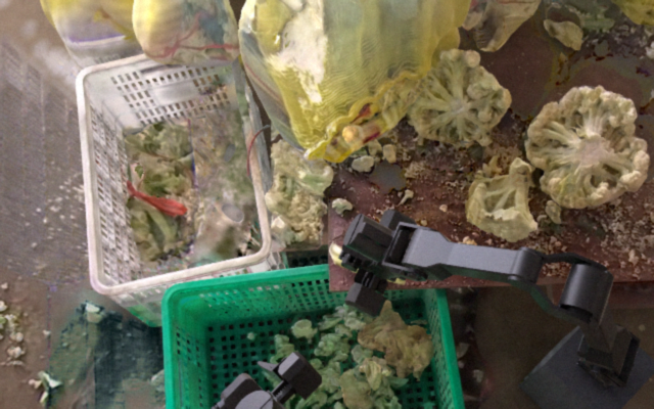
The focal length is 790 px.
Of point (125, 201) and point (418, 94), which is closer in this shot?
point (418, 94)

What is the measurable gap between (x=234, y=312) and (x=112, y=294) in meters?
0.280

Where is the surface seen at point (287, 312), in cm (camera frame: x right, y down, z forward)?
(-8.6, 23.7, 174.2)

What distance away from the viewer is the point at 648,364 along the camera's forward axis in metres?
1.378

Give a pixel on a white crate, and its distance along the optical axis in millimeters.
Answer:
(98, 98), 1781 millimeters

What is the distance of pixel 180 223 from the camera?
71.46 inches

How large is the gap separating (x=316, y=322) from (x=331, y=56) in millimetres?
644

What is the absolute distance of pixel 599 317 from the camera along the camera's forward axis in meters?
1.042

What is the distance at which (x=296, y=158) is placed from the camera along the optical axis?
155.0 cm

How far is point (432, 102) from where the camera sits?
149.8 centimetres

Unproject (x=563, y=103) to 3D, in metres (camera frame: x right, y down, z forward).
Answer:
(0.431, -0.184, 1.447)

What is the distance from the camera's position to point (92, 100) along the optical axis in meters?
1.736

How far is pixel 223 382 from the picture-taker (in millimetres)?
1713

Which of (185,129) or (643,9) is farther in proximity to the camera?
(185,129)

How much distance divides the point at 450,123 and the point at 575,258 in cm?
52.3

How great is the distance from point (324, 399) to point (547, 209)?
60.9cm

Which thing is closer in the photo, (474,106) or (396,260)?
(396,260)

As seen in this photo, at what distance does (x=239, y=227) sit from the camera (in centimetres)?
181.1
